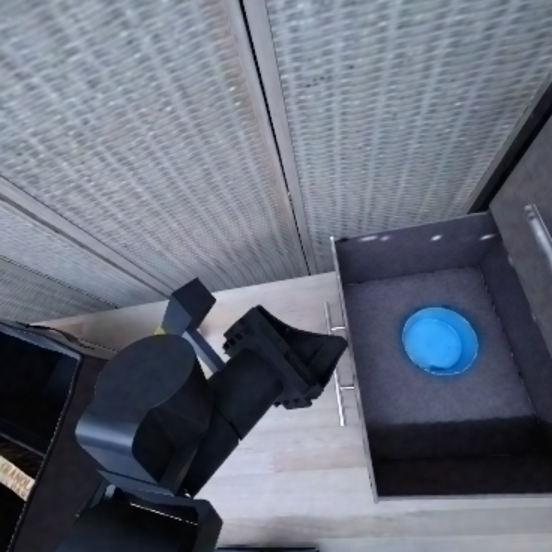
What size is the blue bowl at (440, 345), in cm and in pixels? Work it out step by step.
Physical size ≈ 11.8 cm
Edges: (439, 307), (439, 374)
Apparent size = 374 − 307 = 67 px
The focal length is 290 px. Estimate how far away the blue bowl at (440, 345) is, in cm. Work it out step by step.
Depth = focal length × physical size / apparent size = 290 × 11.8 / 67 = 51.1 cm
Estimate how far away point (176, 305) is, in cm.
22.6
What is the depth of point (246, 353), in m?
0.255
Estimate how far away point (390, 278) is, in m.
0.595
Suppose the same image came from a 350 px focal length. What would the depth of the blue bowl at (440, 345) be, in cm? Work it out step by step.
Depth = focal length × physical size / apparent size = 350 × 11.8 / 67 = 61.6 cm
